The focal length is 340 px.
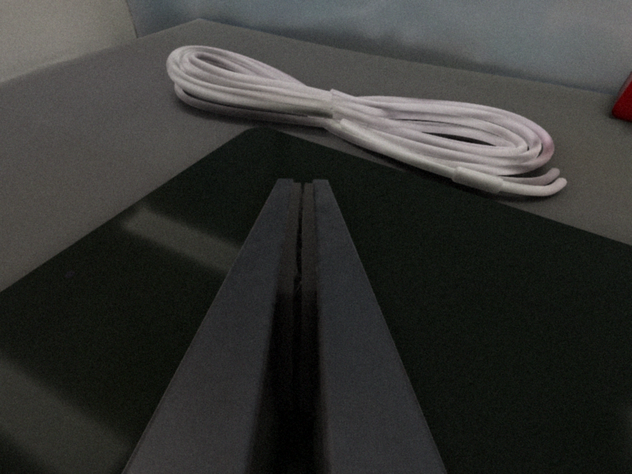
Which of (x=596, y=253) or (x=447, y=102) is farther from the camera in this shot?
(x=447, y=102)

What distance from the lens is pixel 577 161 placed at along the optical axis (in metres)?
0.15

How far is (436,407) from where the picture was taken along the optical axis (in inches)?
2.80

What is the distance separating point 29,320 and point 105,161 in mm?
80

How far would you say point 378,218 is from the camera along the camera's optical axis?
112 millimetres

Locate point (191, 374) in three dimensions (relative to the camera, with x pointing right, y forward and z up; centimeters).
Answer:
(-1.0, 2.8, -1.2)

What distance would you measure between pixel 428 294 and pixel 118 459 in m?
0.08

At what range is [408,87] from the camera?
0.21 m

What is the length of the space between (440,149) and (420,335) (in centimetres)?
8.8

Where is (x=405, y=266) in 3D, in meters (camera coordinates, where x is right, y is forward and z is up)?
(0.026, 0.098, -0.009)

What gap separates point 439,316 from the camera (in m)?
0.09

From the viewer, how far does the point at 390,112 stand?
0.512ft

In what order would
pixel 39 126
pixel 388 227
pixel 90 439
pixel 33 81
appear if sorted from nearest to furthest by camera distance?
pixel 90 439 < pixel 388 227 < pixel 39 126 < pixel 33 81

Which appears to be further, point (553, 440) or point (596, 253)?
point (596, 253)

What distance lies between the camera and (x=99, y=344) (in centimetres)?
7.8

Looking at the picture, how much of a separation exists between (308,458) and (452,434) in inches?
1.14

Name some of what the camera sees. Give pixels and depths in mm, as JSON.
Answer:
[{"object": "white coiled cable", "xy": [326, 110], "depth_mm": 152}]

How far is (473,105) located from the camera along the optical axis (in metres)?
0.17
